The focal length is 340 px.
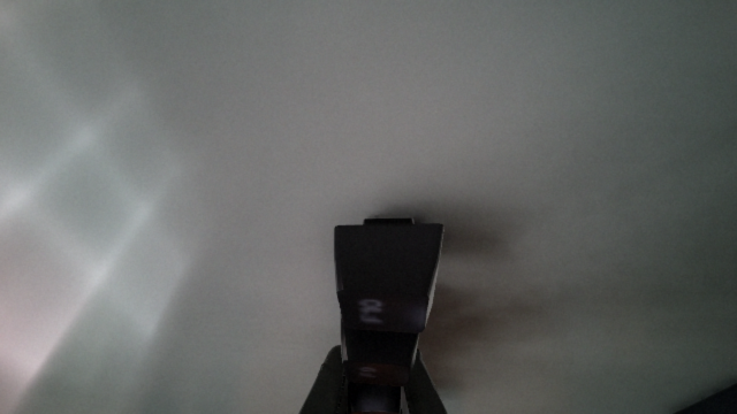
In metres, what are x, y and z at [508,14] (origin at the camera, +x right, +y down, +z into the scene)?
(0.016, -0.021, 0.038)

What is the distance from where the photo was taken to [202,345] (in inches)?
3.97

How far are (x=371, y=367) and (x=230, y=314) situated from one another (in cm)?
4.1

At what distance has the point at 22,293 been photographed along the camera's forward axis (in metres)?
0.08

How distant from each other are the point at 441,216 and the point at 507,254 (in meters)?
0.02

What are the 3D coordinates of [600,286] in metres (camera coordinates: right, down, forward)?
(0.051, 0.018, 0.075)

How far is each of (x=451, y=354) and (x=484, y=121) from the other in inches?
3.12

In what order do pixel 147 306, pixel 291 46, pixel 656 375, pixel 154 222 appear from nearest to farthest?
pixel 291 46, pixel 154 222, pixel 147 306, pixel 656 375

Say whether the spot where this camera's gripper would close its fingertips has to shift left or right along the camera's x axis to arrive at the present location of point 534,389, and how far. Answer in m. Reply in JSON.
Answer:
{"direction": "right", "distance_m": 0.058}

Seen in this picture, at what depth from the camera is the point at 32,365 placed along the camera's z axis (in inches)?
4.50

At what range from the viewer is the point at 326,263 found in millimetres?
71

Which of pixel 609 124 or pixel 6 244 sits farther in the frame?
pixel 6 244

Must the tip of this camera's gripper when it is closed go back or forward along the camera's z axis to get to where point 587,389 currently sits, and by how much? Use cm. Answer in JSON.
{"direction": "forward", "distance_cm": 2.6}

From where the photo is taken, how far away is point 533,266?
0.231 ft

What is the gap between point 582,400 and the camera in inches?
5.10

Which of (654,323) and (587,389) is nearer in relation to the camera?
(654,323)

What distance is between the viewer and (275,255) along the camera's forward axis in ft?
0.23

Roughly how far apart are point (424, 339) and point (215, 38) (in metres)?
0.09

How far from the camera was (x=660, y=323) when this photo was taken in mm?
86

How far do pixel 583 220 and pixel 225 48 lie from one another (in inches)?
2.47

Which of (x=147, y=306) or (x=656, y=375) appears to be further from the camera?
(x=656, y=375)

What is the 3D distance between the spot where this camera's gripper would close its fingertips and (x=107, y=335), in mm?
76

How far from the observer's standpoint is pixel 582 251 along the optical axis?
0.07 m

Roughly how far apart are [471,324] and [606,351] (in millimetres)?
44

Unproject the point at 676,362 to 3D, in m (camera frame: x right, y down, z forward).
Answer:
(0.093, 0.047, 0.103)

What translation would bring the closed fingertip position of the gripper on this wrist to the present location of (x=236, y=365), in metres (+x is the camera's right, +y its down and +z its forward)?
(-0.045, 0.009, 0.016)

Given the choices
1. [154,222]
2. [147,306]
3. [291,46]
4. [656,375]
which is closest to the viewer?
[291,46]
